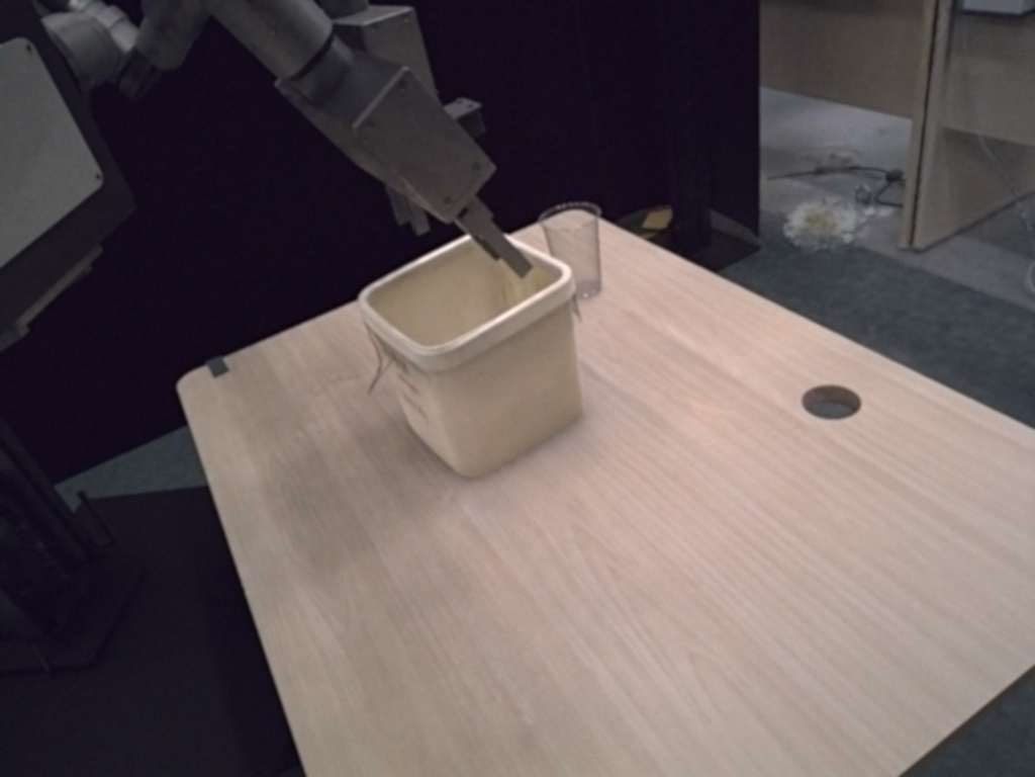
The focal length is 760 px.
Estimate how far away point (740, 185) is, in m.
2.004
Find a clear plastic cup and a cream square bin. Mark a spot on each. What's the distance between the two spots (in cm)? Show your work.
Clear plastic cup: at (577, 224), depth ~ 90.5 cm
Cream square bin: at (496, 394), depth ~ 65.2 cm
Offset in the image plane ~ 21.9 cm
Depth offset = 90.5 - 65.2 = 25.3 cm
Distance = sqrt(offset in the image plane**2 + depth offset**2) = sqrt(21.9**2 + 25.3**2) = 33.5 cm
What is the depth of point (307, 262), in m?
1.951
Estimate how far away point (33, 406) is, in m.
1.785
